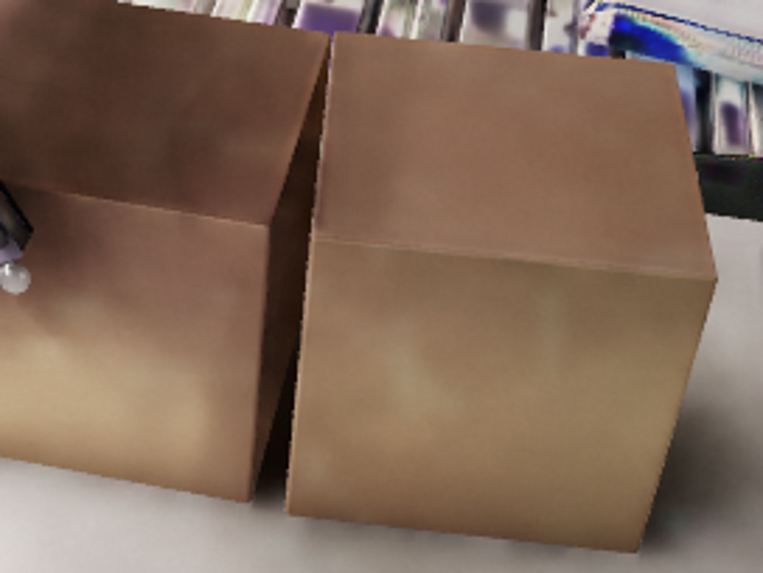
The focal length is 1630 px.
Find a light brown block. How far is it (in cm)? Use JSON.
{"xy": [587, 271], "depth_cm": 23.4}
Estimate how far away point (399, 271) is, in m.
0.237
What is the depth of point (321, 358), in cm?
24.9
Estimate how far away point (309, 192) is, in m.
0.286
